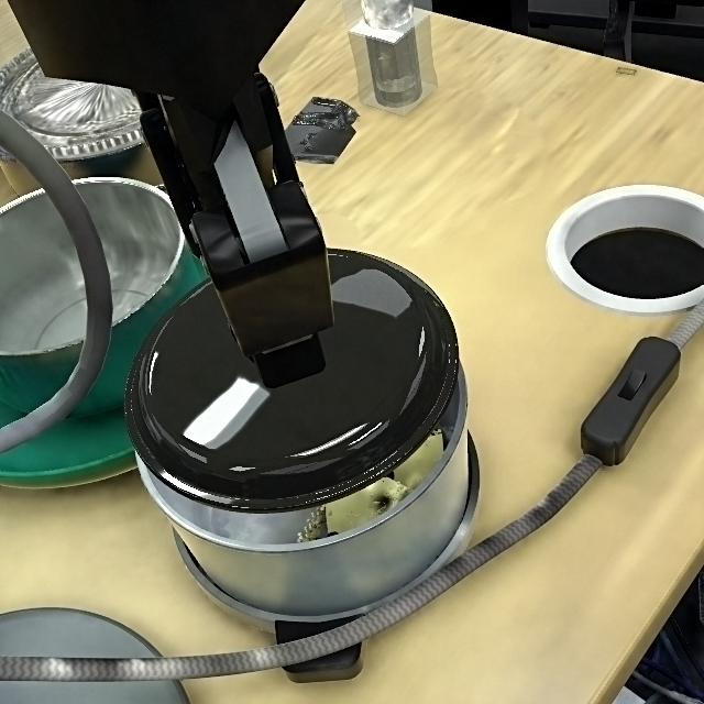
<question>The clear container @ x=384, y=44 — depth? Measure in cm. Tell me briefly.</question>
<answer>I'd estimate 53.8 centimeters.</answer>
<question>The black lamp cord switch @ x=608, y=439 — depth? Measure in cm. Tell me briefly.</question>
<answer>I'd estimate 36.9 centimeters.</answer>
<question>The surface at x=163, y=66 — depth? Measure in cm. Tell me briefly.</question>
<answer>I'd estimate 20.9 centimeters.</answer>
